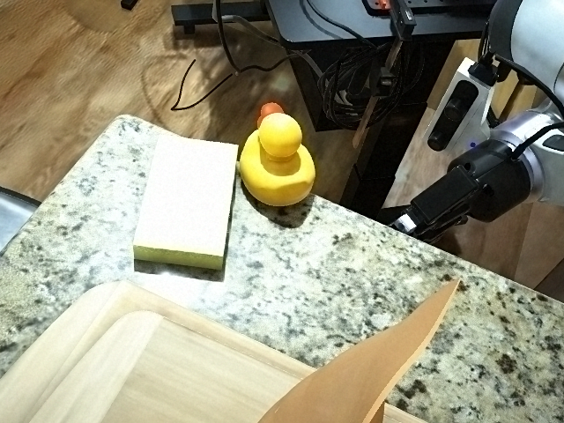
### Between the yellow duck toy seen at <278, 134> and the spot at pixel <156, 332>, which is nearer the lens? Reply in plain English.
Of the spot at pixel <156, 332> and the yellow duck toy seen at <278, 134>, the camera is closer to the spot at pixel <156, 332>.

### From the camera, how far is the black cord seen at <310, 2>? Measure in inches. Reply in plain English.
The distance from the camera to the black cord seen at <310, 2> comes out to 34.1 inches.

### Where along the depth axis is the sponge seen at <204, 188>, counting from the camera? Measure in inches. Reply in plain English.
The estimated depth of the sponge seen at <204, 188> from the camera is 20.8 inches.

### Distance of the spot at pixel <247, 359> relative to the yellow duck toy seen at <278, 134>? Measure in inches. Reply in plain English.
Measured point to point, the yellow duck toy seen at <278, 134> and the spot at pixel <247, 359> are 7.2 inches apart.

